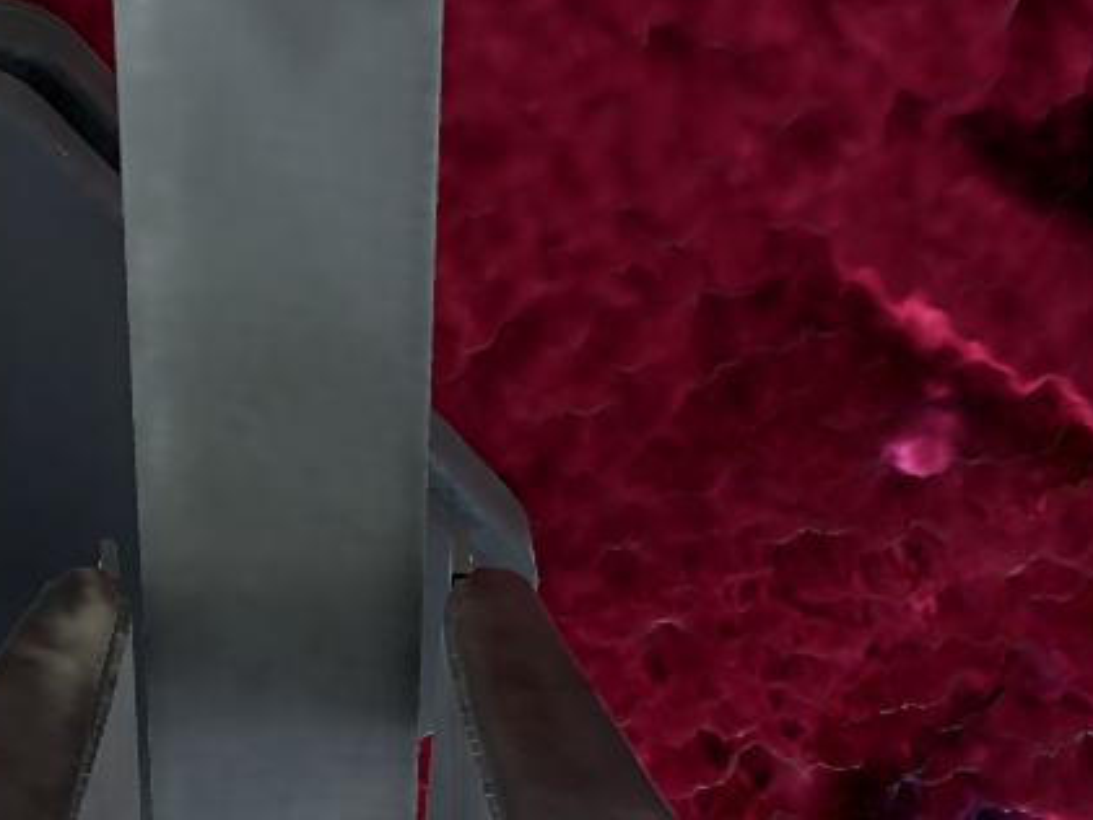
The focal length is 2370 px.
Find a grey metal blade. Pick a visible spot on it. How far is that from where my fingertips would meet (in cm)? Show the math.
Where the fingertips would meet: pixel (283, 648), depth ≈ 13.4 cm
Grey metal blade: pixel (255, 398), depth ≈ 12.3 cm
Forward = object depth - fingertip depth = 12.3 - 13.4 = -1.1 cm
Right of the fingertips ≈ -0.2 cm
Down from the fingertips ≈ -1.5 cm
Total distance = √(forward² + right² + down²) = √((-1.1)² + (-0.2)² + (-1.5)²) = 1.9 cm
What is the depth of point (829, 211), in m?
0.182
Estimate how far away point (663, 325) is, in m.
0.189
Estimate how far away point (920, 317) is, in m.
0.189
